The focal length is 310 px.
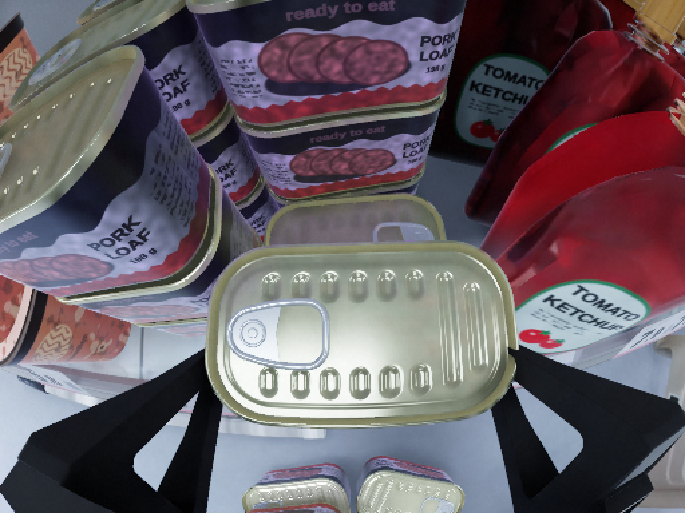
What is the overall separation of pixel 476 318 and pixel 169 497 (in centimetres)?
11.7

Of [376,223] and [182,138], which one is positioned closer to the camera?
[182,138]

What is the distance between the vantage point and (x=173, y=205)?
0.08 m

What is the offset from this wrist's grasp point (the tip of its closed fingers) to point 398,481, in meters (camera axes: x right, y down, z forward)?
(0.045, 0.164, 0.113)

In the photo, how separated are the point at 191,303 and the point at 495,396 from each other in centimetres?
12.0

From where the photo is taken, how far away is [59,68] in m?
0.07

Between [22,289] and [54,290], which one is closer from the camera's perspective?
[54,290]

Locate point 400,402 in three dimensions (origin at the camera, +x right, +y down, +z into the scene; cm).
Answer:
(1.7, 4.3, 8.3)

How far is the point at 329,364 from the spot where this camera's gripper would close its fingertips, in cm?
2.1

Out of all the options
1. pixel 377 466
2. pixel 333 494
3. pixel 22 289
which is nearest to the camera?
pixel 22 289

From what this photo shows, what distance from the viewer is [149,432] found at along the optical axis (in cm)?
5.6

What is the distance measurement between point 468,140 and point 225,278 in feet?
0.60

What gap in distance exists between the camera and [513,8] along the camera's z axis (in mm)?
99

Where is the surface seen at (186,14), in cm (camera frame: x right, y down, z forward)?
(-5.4, -8.4, 7.4)

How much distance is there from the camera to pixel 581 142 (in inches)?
2.80

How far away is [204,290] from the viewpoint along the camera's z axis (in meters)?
0.11

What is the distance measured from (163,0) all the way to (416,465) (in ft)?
1.29

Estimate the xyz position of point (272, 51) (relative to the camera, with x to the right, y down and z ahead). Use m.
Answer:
(-0.022, -0.065, 0.081)

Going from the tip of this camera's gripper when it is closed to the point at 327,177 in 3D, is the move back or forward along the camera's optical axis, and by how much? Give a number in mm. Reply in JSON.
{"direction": "forward", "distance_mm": 46}

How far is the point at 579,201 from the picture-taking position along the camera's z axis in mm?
69

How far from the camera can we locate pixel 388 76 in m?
0.10

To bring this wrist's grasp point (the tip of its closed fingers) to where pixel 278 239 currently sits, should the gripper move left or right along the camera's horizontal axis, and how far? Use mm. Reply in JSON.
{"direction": "left", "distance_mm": 39}

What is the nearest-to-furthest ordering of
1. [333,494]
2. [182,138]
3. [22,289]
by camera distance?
[182,138] < [22,289] < [333,494]

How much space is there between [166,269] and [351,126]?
0.09 metres

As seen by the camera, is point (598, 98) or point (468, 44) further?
point (468, 44)

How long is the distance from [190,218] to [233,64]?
0.05 metres

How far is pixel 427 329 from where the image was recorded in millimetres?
91
